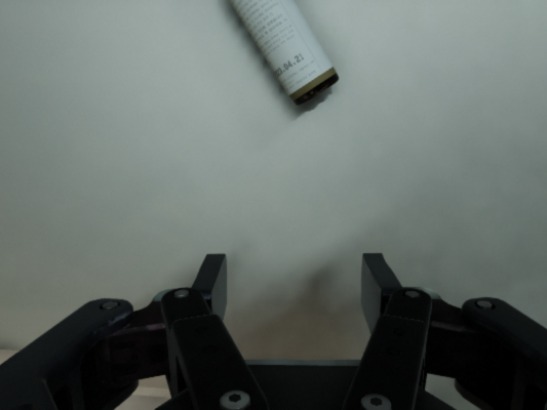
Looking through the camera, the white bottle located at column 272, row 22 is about 20.2 centimetres away.
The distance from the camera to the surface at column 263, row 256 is 25.0 centimetres.
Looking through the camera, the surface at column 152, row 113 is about 23.6 centimetres away.
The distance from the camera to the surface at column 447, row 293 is 25.1 centimetres.
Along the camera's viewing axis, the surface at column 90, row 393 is 13.2 centimetres out.
